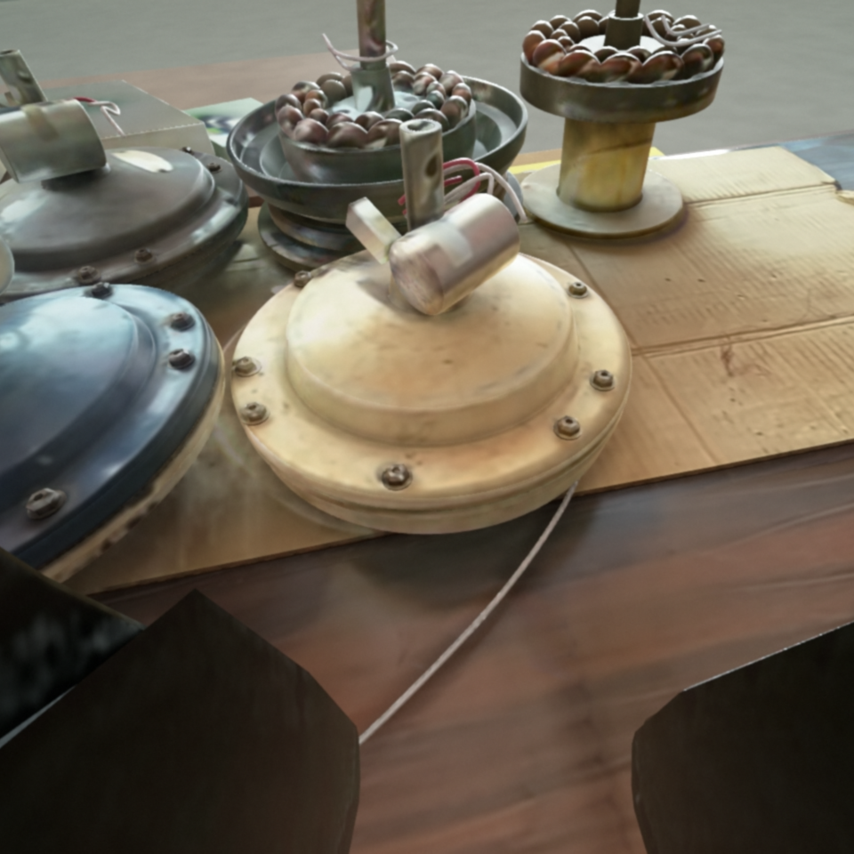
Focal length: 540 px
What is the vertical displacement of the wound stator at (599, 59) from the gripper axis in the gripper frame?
229 millimetres up
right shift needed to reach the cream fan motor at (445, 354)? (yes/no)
no
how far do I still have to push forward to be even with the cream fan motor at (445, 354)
approx. 144 millimetres
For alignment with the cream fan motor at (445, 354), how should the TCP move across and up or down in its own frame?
12 millimetres left, 49 millimetres up
